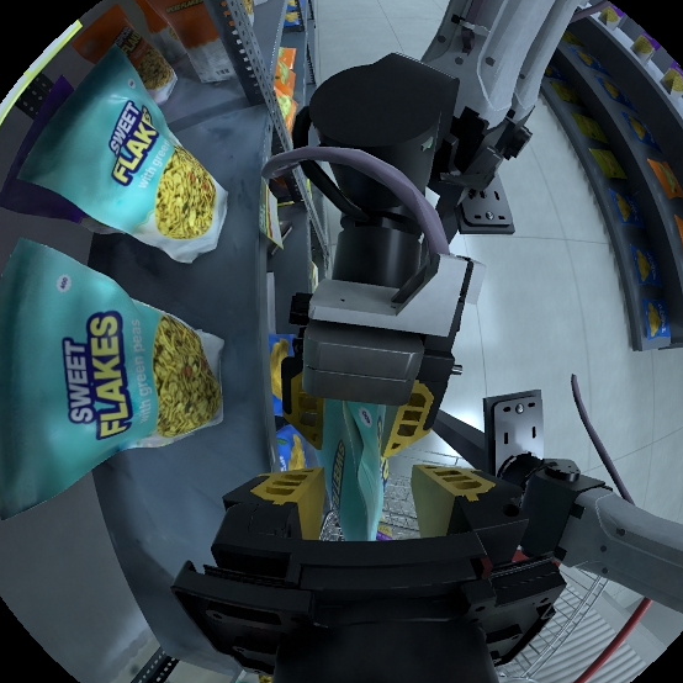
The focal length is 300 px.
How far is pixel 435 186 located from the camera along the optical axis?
0.194m

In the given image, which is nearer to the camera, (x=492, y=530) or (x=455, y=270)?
(x=492, y=530)

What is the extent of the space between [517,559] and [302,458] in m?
0.633

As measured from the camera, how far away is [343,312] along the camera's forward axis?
0.102m

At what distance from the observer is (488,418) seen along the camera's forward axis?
313mm

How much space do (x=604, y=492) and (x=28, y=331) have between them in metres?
0.448

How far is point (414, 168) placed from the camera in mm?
116

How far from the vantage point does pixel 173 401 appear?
248 millimetres

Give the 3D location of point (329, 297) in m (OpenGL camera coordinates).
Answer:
(-0.004, 0.016, -0.111)

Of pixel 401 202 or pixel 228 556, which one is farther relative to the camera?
pixel 401 202

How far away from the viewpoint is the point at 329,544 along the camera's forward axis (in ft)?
0.201

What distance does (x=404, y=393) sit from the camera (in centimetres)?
10.3

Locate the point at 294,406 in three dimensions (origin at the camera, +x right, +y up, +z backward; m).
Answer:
(-0.029, -0.039, -0.175)

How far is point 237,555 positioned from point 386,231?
168 millimetres

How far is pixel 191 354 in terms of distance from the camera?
283mm

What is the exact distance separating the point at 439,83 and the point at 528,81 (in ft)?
0.554

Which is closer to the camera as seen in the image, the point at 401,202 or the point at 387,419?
the point at 401,202
